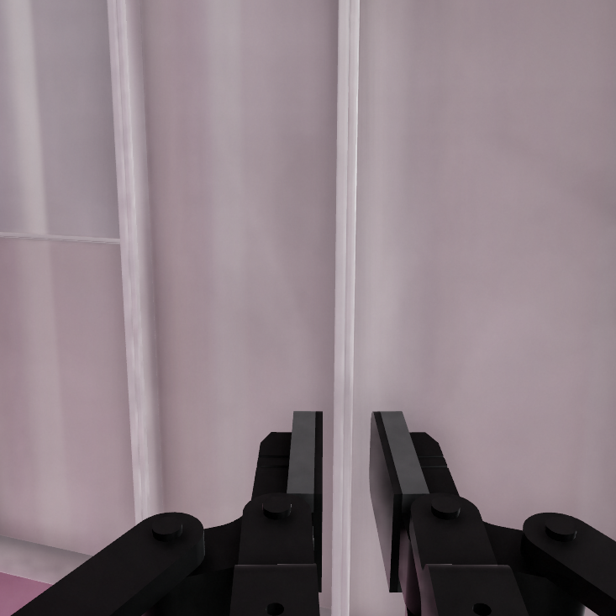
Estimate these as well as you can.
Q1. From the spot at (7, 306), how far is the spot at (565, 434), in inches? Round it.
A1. I get 6 in.

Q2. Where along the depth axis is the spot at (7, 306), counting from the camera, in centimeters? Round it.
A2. I'd say 22 cm.

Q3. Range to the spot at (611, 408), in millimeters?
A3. 168 mm or so.

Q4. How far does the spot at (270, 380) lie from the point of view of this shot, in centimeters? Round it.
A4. Approximately 20 cm.

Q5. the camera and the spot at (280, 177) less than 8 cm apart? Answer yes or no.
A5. No.

